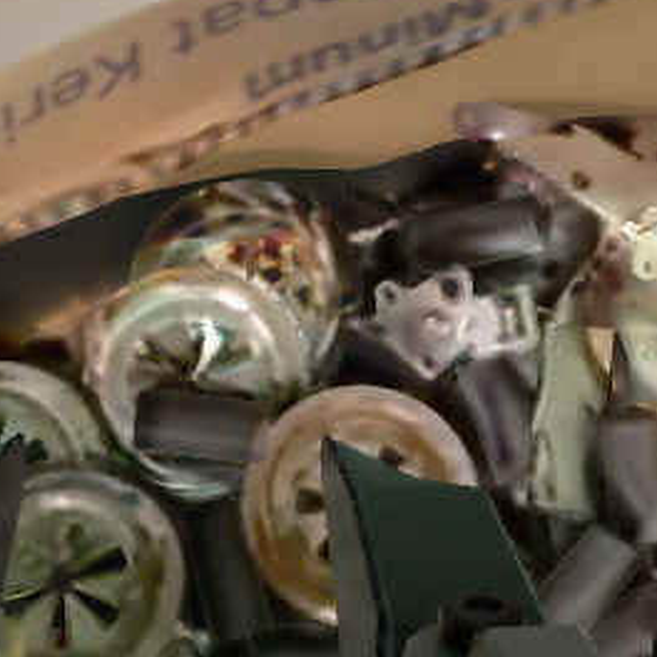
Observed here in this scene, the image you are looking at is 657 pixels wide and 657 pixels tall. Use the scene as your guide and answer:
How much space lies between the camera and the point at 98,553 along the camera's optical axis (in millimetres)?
222

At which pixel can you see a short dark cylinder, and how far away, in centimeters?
(215, 434), 22.2 centimeters

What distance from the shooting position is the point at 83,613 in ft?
0.72

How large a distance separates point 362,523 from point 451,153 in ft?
0.48

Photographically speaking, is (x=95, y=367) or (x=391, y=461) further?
(x=391, y=461)

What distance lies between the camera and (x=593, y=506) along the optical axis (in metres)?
0.23

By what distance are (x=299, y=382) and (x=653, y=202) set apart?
0.216 feet

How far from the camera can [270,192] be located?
229 millimetres

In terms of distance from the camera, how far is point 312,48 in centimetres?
16.6

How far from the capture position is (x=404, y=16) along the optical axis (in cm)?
16.5

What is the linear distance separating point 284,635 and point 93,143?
9.9cm

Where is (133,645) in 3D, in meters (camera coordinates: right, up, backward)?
(-0.030, -0.049, -0.222)

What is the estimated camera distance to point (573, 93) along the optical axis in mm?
242

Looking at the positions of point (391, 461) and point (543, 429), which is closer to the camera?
point (543, 429)

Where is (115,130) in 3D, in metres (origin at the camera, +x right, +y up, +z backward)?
(-0.025, 0.023, -0.168)

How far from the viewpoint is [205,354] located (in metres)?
0.23
